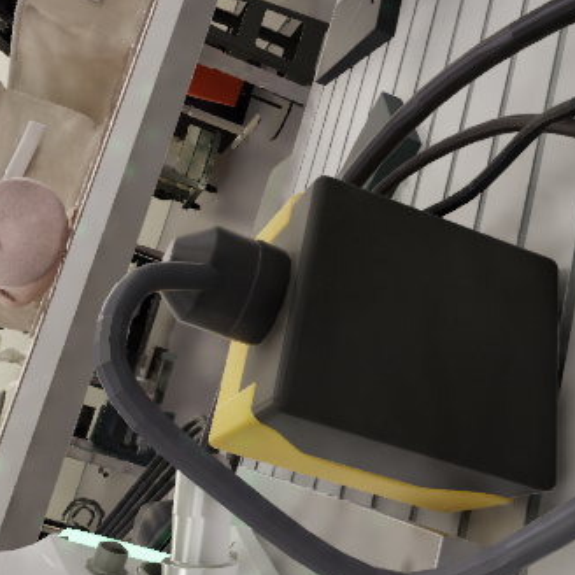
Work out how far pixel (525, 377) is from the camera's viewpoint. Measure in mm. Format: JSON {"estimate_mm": 209}
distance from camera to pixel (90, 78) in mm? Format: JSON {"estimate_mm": 933}
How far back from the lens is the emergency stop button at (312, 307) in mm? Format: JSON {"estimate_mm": 192}
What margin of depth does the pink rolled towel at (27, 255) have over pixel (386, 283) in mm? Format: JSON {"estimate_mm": 331}
